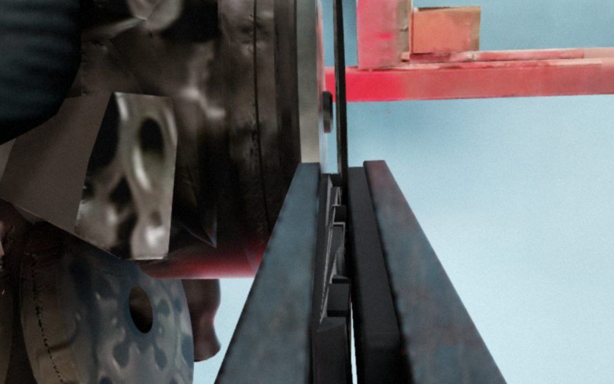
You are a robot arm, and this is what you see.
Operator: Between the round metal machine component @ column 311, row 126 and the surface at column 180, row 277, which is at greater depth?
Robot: The surface at column 180, row 277
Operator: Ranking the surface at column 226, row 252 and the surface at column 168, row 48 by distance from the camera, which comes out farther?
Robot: The surface at column 226, row 252
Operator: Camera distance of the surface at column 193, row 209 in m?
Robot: 0.128 m
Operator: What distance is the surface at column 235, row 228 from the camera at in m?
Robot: 0.139 m
